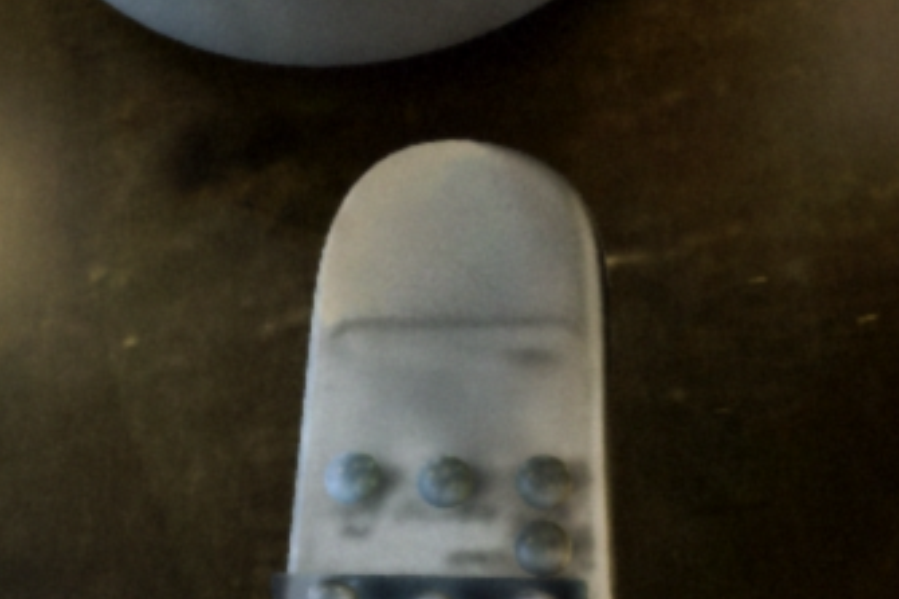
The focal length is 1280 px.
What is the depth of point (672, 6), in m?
0.250
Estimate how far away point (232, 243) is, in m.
0.252
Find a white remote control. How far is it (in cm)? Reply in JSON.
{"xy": [489, 425], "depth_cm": 16.3}
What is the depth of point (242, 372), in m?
0.246
